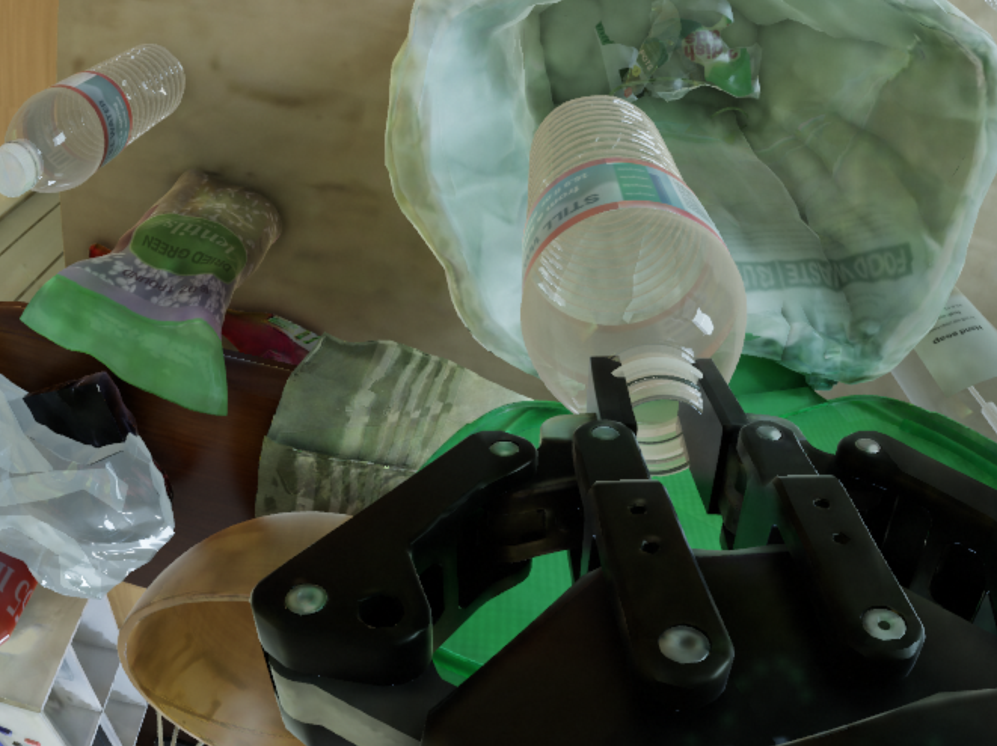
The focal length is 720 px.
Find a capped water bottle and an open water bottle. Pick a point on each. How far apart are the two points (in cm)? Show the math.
Capped water bottle: pixel (127, 92), depth ≈ 39.3 cm
Open water bottle: pixel (614, 293), depth ≈ 16.8 cm
Gap across the image ≈ 29.6 cm
Depth gap = 39.3 − 16.8 = 22.5 cm
Straight-line distance = √(gap across the image² + depth gap²) = √(29.6² + 22.5²) = 37.2 cm
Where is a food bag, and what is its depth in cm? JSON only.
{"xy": [142, 294], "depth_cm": 38.9}
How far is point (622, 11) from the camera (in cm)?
44.4
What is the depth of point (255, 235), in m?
0.480
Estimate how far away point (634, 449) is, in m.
0.121
